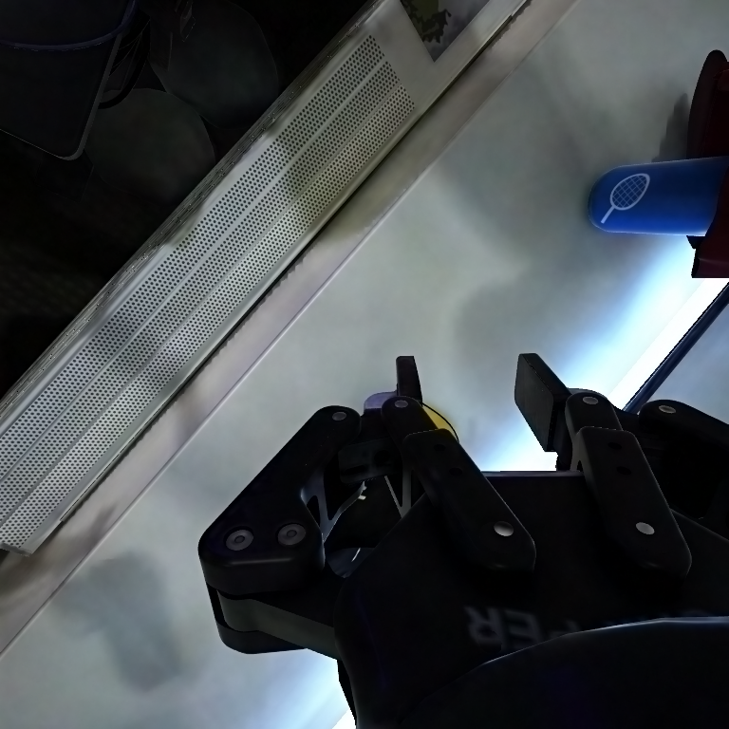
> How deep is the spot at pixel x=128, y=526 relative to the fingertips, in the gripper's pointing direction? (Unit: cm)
about 11.6 centimeters
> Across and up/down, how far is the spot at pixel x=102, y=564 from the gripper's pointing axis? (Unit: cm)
27.7 centimeters to the left / 24.0 centimeters down
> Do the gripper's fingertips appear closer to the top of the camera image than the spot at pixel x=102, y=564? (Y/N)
Y
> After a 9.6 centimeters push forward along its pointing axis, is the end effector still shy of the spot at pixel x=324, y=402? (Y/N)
Y
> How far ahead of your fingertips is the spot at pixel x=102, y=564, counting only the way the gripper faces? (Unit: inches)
about 4.0 inches
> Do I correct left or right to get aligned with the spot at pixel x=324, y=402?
left
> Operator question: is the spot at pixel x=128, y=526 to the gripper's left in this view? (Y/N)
Y
